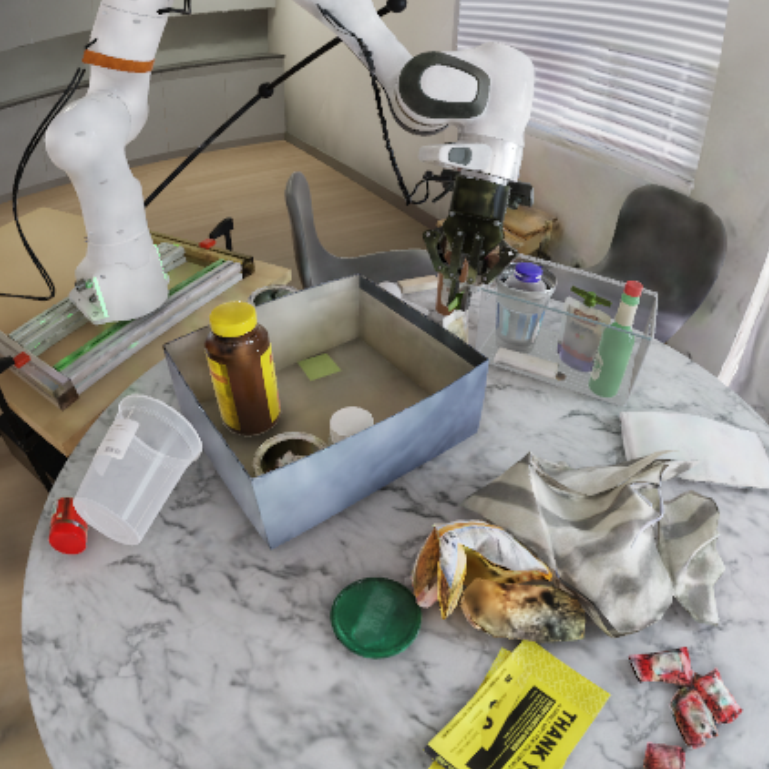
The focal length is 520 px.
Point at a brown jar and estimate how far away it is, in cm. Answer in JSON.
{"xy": [237, 378], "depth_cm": 57.9}
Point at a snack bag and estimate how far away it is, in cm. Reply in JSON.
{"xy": [489, 545], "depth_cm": 45.2}
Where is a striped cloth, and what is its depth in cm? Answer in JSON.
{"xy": [640, 576], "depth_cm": 44.1}
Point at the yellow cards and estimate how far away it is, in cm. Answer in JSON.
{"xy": [549, 742], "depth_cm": 35.3}
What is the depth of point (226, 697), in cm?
37.5
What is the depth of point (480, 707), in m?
0.383
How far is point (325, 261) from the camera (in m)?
1.632
